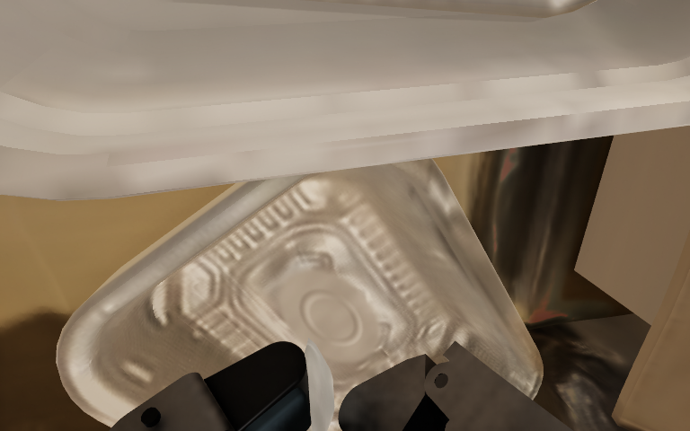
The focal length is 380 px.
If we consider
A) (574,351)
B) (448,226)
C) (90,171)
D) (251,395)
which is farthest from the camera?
(574,351)

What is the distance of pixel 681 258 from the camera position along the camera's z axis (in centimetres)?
11.4

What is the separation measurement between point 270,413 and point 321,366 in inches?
0.67

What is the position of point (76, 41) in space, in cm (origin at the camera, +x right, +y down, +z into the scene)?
(-5.0, -3.2, 7.0)

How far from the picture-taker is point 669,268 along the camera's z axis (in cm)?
17.2

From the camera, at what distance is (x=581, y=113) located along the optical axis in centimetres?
6.9

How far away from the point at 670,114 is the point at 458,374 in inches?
2.82

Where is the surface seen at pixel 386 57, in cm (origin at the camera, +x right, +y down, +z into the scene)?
(0.9, -3.3, 7.8)

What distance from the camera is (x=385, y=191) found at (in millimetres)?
147

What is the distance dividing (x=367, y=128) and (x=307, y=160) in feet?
0.037

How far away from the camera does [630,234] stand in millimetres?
189

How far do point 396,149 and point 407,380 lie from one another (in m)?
0.070

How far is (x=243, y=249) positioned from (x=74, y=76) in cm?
10.3

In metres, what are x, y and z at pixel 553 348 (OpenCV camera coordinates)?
(0.124, 0.079, 0.224)

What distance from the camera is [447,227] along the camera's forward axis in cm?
13.3

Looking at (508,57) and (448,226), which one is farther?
(448,226)

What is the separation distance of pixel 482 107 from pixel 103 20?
7.6 cm

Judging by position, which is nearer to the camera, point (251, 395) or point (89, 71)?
point (89, 71)

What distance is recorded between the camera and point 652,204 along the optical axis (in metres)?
0.176

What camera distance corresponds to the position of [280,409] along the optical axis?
0.096 meters

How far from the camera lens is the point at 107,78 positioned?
0.067 metres

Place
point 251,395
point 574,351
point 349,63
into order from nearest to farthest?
1. point 349,63
2. point 251,395
3. point 574,351
